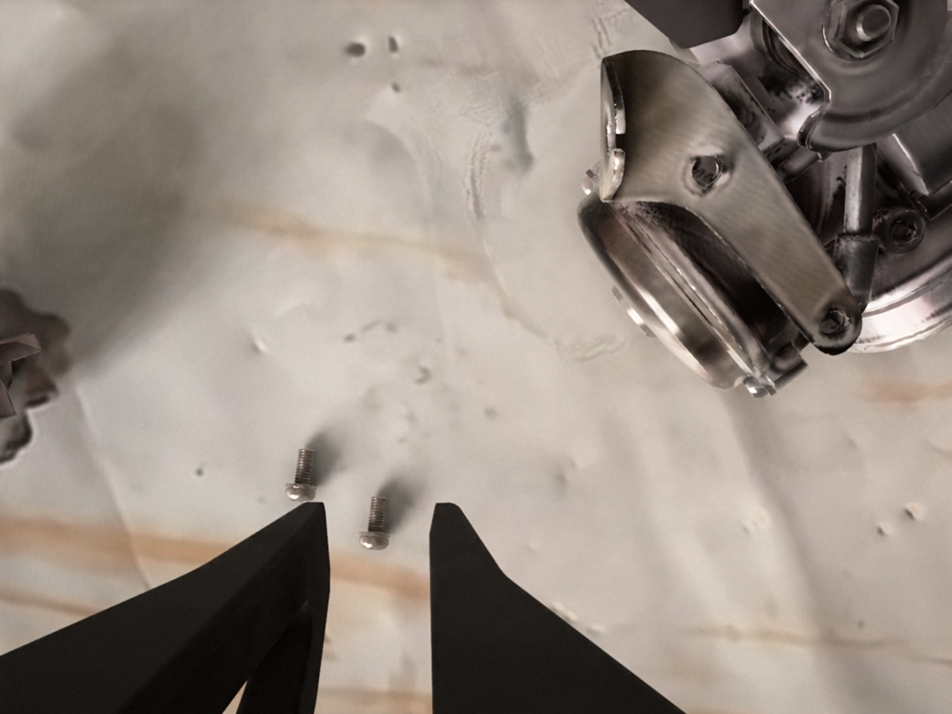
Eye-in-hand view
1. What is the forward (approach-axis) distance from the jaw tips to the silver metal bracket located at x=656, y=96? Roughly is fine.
7 cm
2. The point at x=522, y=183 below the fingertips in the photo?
No
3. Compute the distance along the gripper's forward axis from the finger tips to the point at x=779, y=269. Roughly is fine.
6 cm
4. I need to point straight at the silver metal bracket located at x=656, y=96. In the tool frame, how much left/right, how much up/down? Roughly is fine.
5 cm right / 5 cm up
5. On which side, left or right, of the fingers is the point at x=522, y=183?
Right
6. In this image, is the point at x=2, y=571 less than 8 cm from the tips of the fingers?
No
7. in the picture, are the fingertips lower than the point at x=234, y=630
No
